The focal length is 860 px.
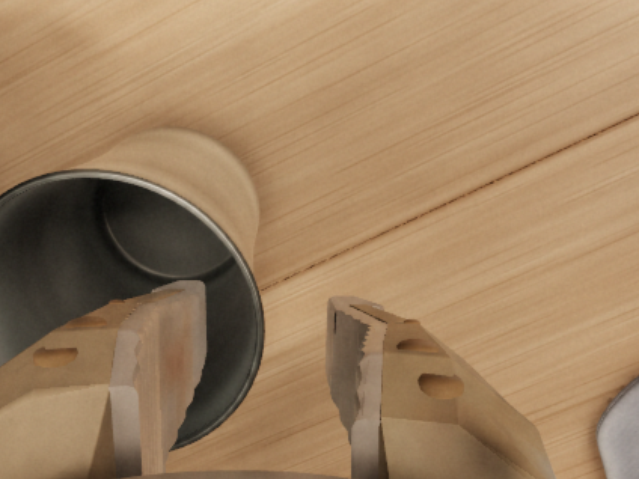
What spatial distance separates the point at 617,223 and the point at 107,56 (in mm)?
185

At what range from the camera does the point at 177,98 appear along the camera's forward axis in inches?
11.52

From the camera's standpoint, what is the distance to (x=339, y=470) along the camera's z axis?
34.3 centimetres

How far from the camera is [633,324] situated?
0.317 metres

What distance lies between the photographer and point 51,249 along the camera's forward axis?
0.263 metres

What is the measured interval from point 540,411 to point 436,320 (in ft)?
0.181

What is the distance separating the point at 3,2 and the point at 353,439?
0.222m

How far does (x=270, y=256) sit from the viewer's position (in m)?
0.312

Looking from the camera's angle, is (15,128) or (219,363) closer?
(219,363)

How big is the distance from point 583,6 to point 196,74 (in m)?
0.128

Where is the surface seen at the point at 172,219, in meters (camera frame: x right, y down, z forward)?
(-0.052, -0.007, 0.304)

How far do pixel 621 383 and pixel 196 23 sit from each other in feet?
0.661

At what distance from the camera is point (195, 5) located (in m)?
0.281

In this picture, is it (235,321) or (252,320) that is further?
(235,321)

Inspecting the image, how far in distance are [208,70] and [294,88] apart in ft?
0.097

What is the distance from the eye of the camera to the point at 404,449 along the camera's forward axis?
0.396ft

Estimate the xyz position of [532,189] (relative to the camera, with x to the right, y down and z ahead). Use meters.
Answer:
(0.073, -0.017, 0.300)

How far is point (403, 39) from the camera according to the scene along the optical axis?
0.930 feet

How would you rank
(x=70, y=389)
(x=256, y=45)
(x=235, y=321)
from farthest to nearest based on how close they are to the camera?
1. (x=256, y=45)
2. (x=235, y=321)
3. (x=70, y=389)

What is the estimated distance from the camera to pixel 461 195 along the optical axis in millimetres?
302

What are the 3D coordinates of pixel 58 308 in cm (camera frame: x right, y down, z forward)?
(-7.9, 2.1, 26.0)

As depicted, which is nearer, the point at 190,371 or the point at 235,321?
the point at 190,371

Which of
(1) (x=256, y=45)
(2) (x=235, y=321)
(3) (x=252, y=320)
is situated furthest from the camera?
(1) (x=256, y=45)
